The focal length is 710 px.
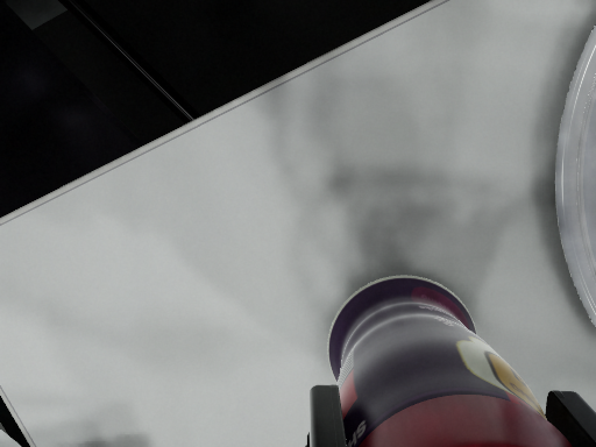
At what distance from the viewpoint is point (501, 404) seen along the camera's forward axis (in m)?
0.133

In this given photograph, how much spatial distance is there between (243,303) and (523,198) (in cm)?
9.8

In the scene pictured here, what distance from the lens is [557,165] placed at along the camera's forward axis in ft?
0.709

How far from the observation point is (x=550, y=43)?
22.0cm

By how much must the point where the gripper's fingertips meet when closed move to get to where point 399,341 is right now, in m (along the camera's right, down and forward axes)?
(-0.009, -0.018, 0.004)

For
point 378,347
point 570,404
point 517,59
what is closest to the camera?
point 570,404

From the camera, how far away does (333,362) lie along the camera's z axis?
0.760 ft

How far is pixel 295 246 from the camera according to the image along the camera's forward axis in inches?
9.22

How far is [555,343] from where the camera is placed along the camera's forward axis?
0.238 meters

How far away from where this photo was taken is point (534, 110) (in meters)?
0.224

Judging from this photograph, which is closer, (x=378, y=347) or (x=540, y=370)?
(x=378, y=347)

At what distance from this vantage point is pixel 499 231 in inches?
9.11

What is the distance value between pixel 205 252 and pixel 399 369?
9.8 centimetres

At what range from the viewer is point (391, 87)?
22.4 centimetres

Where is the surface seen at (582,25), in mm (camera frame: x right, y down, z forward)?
(88, -61, 219)

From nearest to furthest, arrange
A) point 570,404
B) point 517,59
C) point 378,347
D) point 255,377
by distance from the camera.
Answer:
point 570,404 → point 378,347 → point 517,59 → point 255,377

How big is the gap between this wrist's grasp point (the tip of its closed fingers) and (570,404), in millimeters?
30

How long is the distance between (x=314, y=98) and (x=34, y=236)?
0.104 meters

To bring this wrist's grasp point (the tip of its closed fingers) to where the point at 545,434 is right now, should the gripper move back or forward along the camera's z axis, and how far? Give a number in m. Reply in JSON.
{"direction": "back", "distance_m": 0.040}

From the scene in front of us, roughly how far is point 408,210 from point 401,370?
85 millimetres

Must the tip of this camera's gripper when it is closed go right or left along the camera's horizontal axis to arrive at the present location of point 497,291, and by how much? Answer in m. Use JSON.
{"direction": "right", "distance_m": 0.033}

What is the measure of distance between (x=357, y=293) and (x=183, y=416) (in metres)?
0.076

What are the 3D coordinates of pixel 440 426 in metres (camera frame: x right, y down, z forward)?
(0.025, 0.036, 0.125)

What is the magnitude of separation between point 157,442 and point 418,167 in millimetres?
131

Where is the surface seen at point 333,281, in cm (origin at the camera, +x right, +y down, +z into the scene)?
(1.2, 1.9, 23.6)

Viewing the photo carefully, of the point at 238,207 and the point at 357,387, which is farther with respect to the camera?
the point at 238,207

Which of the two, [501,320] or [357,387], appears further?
[501,320]
